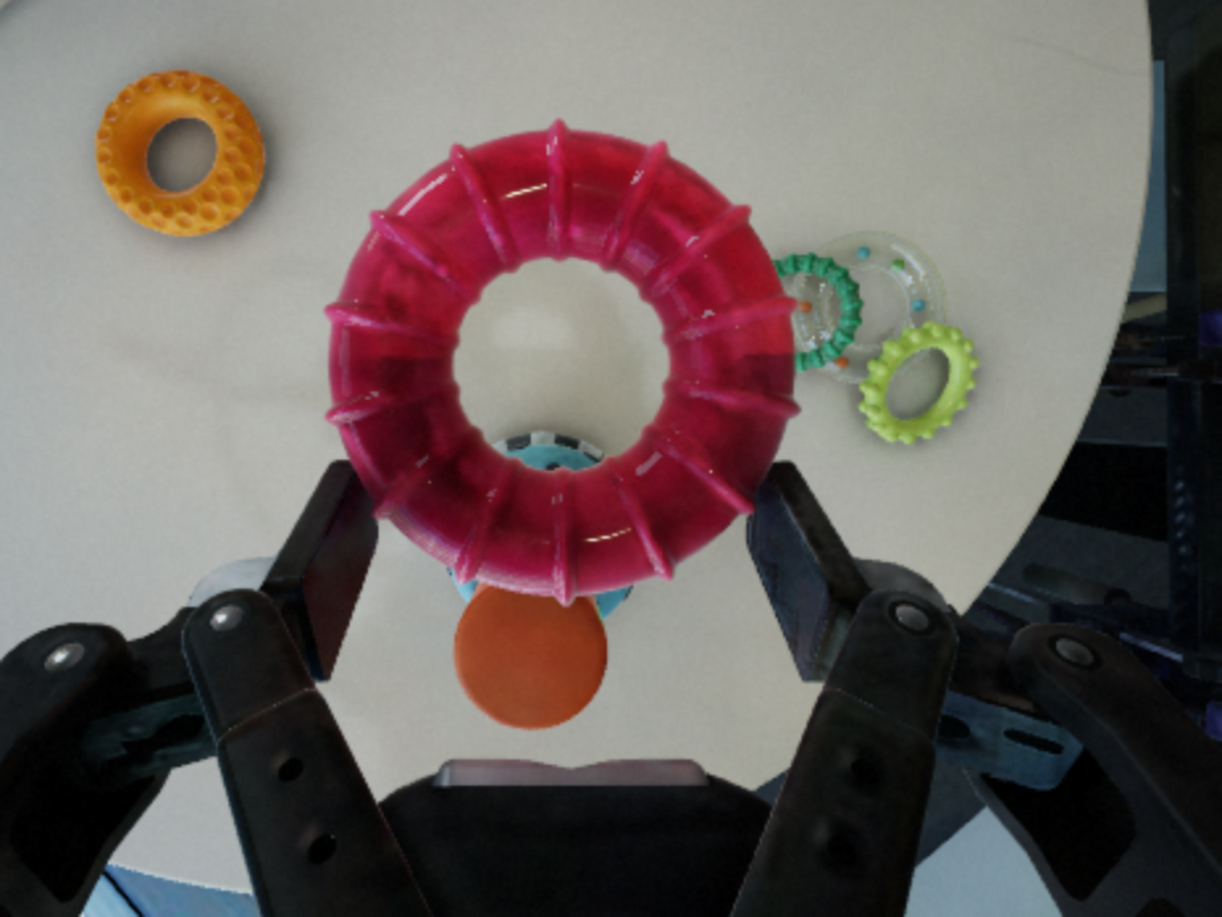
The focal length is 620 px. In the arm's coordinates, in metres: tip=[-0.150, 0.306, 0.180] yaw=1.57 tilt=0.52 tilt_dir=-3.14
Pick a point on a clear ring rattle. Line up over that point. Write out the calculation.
Clear ring rattle: at (905, 264)
Spot straight below the gripper: (555, 439)
Gap right in the picture ≈ 0.187 m
Gap up in the picture ≈ 0.093 m
Picture right, in the arm's axes = (cos(yaw), sin(yaw)) = (cos(1.57), sin(1.57)) = (0.001, 1.000)
Picture up, in the arm's axes = (-sin(yaw), cos(yaw)) = (-1.000, 0.001)
Move = gap right × picture right + gap up × picture up = 0.187 × (0.001, 1.000) + 0.093 × (-1.000, 0.001) = (-0.093, 0.187) m
Goal = tip + move = (-0.150, 0.306) + (-0.093, 0.187) = (-0.243, 0.493) m
Distance to move = √((-0.093)² + 0.187²) = 0.209 m
Lined up before the move (within 0.02 m)? 0.209 ≥ 0.02, so no
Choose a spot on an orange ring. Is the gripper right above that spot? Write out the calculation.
Orange ring: at (180, 88)
Spot straight below the gripper: (555, 439)
Gap right in the picture ≈ -0.199 m
Gap up in the picture ≈ 0.188 m
Picture right, in the arm's axes = (cos(yaw), sin(yaw)) = (cos(1.57), sin(1.57)) = (0.001, 1.000)
Picture up, in the arm's axes = (-sin(yaw), cos(yaw)) = (-1.000, 0.001)
Move = gap right × picture right + gap up × picture up = -0.199 × (0.001, 1.000) + 0.188 × (-1.000, 0.001) = (-0.188, -0.199) m
Goal = tip + move = (-0.150, 0.306) + (-0.188, -0.199) = (-0.338, 0.107) m
Distance to move = √((-0.188)² + (-0.199)²) = 0.274 m
Lined up (within 0.02 m)? 0.274 ≥ 0.02, so no
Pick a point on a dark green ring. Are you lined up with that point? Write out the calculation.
Dark green ring: at (850, 327)
Spot straight below the gripper: (555, 439)
Gap right in the picture ≈ 0.151 m
Gap up in the picture ≈ 0.057 m
Picture right, in the arm's axes = (cos(yaw), sin(yaw)) = (cos(1.57), sin(1.57)) = (0.001, 1.000)
Picture up, in the arm's axes = (-sin(yaw), cos(yaw)) = (-1.000, 0.001)
Move = gap right × picture right + gap up × picture up = 0.151 × (0.001, 1.000) + 0.057 × (-1.000, 0.001) = (-0.057, 0.151) m
Goal = tip + move = (-0.150, 0.306) + (-0.057, 0.151) = (-0.207, 0.457) m
Distance to move = √((-0.057)² + 0.151²) = 0.161 m
Lined up (within 0.02 m)? 0.161 ≥ 0.02, so no
